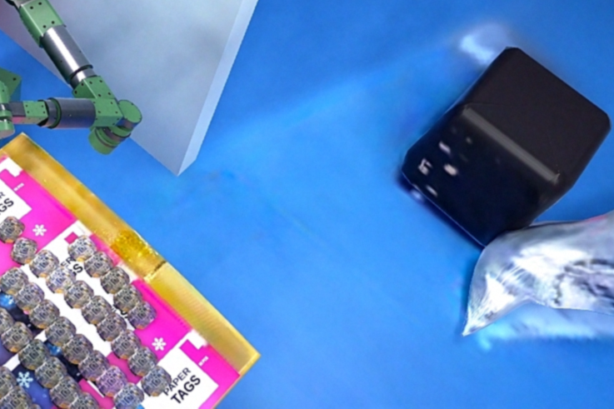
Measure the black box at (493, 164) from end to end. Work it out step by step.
Actual size ≈ 59.8 cm
Edge pixels: (446, 214), (569, 85)
Size in the image = √((569 − 446)² + (214 − 85)²) = 178 px
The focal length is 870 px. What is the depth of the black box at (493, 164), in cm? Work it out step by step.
Distance from the camera = focal length × actual size / size in the image = 870 × 59.8 / 178 = 292.3 cm
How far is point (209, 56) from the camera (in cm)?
246.3
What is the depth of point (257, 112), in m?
3.200
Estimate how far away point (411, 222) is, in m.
3.079
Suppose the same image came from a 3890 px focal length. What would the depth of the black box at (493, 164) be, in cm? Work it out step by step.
Distance from the camera = focal length × actual size / size in the image = 3890 × 59.8 / 178 = 1306.9 cm
